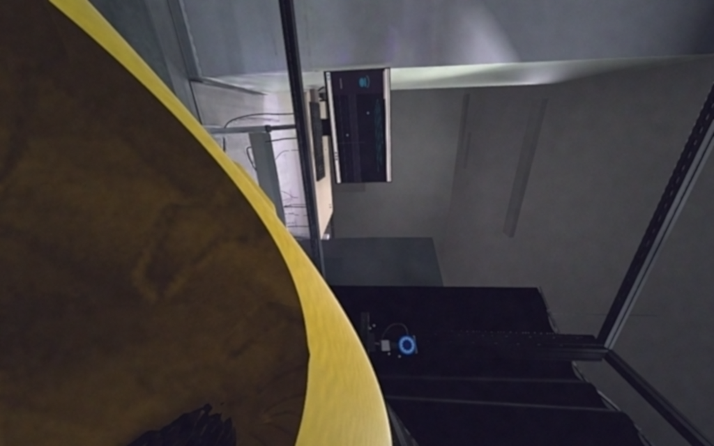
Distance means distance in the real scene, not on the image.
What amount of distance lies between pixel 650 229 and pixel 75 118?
143.1cm

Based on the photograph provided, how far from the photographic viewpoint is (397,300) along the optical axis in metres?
1.581

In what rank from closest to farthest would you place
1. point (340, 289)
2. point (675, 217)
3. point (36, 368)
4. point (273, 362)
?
point (36, 368)
point (273, 362)
point (675, 217)
point (340, 289)

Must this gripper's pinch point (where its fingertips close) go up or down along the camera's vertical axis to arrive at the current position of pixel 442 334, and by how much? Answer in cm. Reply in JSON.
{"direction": "down", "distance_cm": 49.8}

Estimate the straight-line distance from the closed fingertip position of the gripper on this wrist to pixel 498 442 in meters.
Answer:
1.393

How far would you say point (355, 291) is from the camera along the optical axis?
64.51 inches

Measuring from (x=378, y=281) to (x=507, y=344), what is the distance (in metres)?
0.887

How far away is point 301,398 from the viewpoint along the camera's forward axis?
84 millimetres

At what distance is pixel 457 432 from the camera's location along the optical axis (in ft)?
3.316

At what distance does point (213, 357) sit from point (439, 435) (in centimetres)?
135.7

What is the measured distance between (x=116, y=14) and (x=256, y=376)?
1.576 meters

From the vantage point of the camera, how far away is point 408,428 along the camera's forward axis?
1027 mm

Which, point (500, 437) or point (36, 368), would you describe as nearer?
point (36, 368)

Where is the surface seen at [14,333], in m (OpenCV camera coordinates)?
(-0.041, 0.013, 0.028)

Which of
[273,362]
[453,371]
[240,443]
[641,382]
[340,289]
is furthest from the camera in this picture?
[340,289]

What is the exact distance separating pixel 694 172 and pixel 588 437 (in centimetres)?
110.0

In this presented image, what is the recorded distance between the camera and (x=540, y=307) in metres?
1.498

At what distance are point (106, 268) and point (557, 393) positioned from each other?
174.5 centimetres

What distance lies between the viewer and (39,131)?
0.026m

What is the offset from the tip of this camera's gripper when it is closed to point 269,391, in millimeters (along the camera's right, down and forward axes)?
(-11, -1, 7)

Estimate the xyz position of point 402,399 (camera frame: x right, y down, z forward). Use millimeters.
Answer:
(219, 846, 1119)

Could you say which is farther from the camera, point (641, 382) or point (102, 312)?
point (641, 382)

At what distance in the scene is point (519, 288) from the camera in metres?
1.579

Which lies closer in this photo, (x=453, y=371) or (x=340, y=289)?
(x=453, y=371)

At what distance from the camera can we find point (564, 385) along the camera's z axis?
1.184 metres

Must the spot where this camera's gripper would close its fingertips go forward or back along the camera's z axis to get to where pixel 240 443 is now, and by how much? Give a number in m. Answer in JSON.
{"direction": "forward", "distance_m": 0.069}

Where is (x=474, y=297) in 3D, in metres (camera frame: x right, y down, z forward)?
(0.785, 0.496, 1.562)
